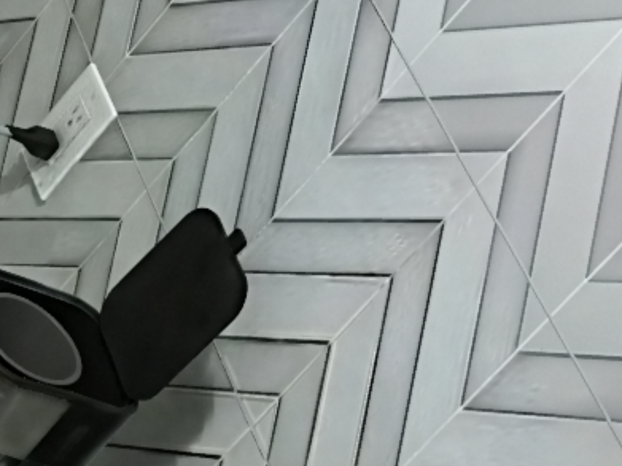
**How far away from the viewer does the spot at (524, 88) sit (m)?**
2.12

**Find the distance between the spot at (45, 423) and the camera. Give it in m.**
2.19

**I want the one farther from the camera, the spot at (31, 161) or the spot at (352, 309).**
spot at (31, 161)

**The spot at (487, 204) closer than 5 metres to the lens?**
yes

